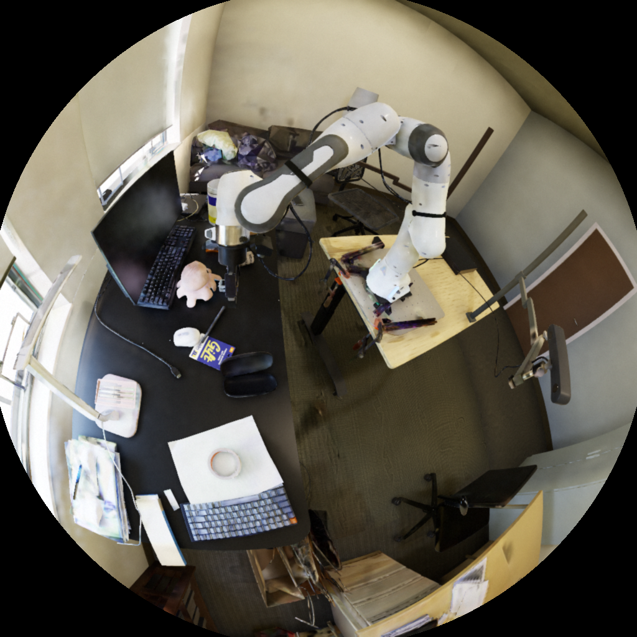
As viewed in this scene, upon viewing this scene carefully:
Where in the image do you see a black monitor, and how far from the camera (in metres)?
(124, 236), 0.452 metres

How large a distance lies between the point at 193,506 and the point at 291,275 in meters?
1.712

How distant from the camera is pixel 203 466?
1.603ft

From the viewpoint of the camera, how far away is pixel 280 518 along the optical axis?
439 millimetres

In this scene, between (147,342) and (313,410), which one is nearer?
(147,342)

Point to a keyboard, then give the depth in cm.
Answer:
(237, 517), 41.7 cm

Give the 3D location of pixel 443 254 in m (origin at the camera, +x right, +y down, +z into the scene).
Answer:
(0.824, -0.419, 1.302)

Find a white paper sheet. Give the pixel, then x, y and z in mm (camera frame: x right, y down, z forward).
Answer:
(196,467), at (-345, 420, 481)

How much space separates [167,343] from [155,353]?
2.18 inches

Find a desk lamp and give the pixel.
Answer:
(125, 427)

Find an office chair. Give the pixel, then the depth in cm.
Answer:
(500, 489), 61.1 cm

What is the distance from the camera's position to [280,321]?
0.802 meters

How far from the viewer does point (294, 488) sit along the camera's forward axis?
534 mm

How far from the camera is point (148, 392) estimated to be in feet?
1.785

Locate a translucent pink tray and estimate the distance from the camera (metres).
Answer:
[132, 405], 0.497 metres

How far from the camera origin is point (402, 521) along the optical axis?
106.8 centimetres

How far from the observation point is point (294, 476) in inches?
21.80

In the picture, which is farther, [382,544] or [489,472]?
[382,544]

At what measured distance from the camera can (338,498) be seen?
1.102 metres

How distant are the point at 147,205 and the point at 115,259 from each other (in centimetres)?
23.9

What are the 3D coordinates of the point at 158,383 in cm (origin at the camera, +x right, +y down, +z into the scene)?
(-50.1, 20.3, 56.9)

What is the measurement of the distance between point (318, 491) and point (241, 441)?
2.966 feet

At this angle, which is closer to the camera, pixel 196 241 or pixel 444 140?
pixel 444 140
